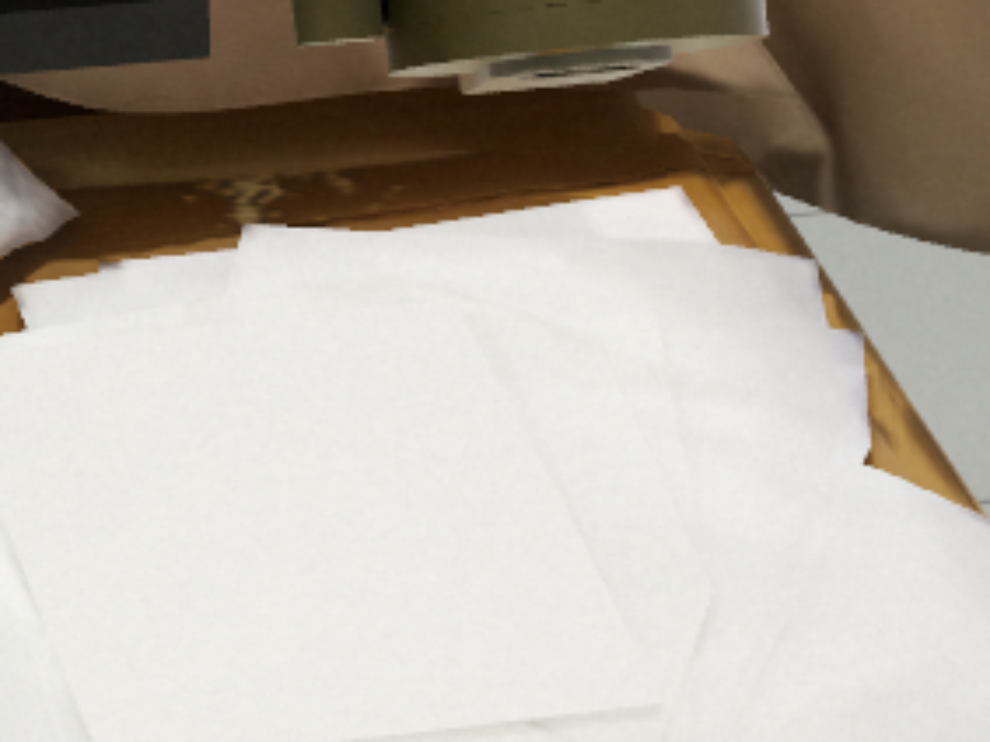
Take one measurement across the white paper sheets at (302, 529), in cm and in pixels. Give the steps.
Real span ≈ 18.0 cm
Edge pixels: (21, 562), (559, 499)
Span in the image = sqrt((559 - 21)^2 + (562 - 499)^2) = 542 px
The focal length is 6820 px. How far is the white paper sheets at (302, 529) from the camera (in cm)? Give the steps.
Depth = focal length * real span / span in the image = 6820 * 18.0 / 542 = 226.5 cm
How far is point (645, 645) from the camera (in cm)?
219.1
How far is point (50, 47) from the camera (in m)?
1.458
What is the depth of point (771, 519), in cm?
228.0
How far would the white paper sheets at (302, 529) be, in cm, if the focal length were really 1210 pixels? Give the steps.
Depth = focal length * real span / span in the image = 1210 * 18.0 / 542 = 40.2 cm
